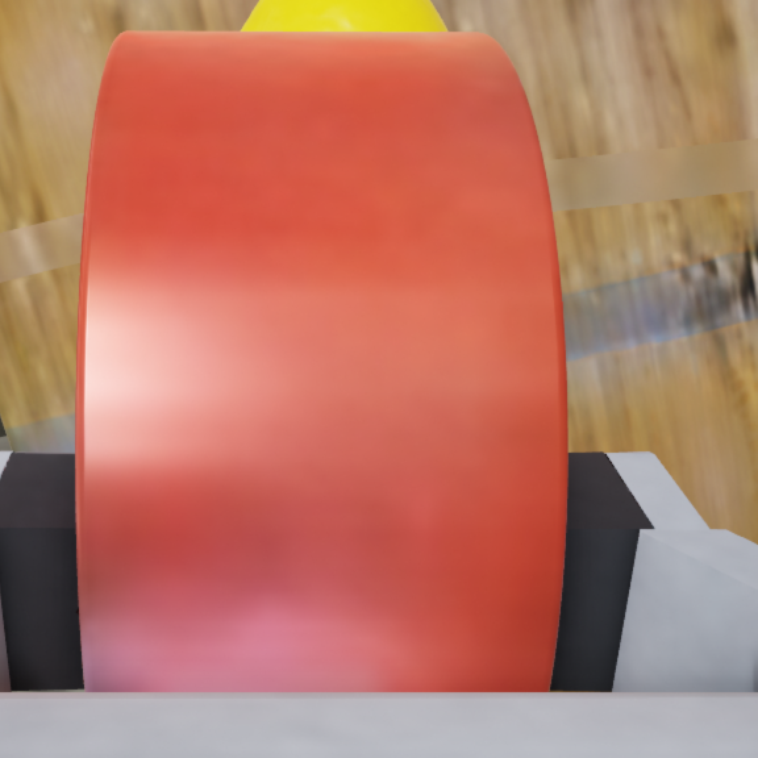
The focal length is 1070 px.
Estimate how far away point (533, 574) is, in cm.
8.7
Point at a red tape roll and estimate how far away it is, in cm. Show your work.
Location: (321, 182)
Opposite edges: (76, 361), (565, 361)
Apparent size = 565 − 76 = 489 px
Real size ≈ 4.0 cm
Depth = focal length × real size / apparent size = 1070 × 4.0 / 489 = 8.8 cm
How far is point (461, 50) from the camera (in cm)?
10.7
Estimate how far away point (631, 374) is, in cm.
29.7
